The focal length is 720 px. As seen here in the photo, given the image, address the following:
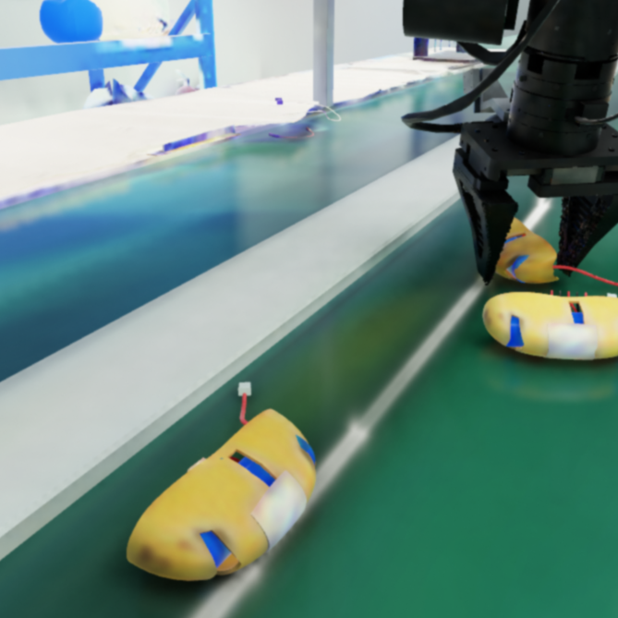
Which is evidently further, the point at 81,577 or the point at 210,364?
the point at 210,364

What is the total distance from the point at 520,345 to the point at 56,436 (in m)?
0.246

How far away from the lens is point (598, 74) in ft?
1.346

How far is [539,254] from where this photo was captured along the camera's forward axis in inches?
19.24

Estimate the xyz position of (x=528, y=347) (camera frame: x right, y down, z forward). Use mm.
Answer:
(121, 21, 390)

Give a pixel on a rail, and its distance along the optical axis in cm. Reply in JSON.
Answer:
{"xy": [201, 339], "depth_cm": 40.2}

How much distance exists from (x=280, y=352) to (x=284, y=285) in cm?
7.6

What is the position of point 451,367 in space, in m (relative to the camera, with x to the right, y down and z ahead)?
(0.079, 0.032, 0.393)

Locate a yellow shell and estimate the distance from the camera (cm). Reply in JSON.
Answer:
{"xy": [550, 330], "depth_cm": 38.7}

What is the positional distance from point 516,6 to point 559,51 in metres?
0.035

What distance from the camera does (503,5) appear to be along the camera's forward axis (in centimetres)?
39.8

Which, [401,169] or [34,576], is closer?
[34,576]

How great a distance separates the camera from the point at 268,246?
550 millimetres

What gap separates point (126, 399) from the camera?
343 millimetres

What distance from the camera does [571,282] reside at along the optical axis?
1.671 ft

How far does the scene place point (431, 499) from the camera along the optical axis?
28.9 cm

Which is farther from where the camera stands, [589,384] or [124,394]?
[589,384]

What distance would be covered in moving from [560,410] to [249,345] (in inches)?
6.56

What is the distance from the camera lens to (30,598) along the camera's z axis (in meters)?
0.245
